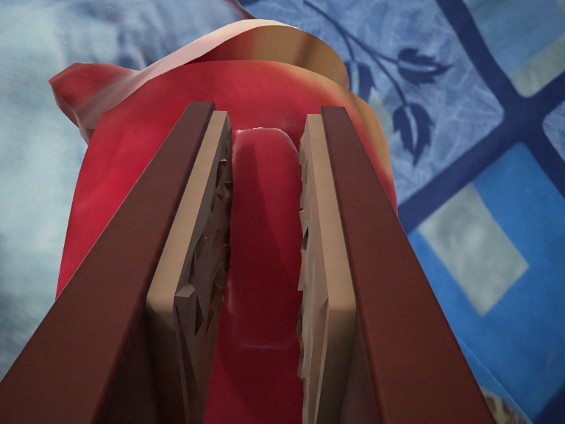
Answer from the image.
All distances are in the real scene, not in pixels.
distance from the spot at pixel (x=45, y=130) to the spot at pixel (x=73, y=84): 6 centimeters.
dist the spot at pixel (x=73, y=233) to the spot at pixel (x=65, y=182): 13 centimeters.
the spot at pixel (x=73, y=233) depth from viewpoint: 9 centimeters.
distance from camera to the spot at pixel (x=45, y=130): 21 centimeters.
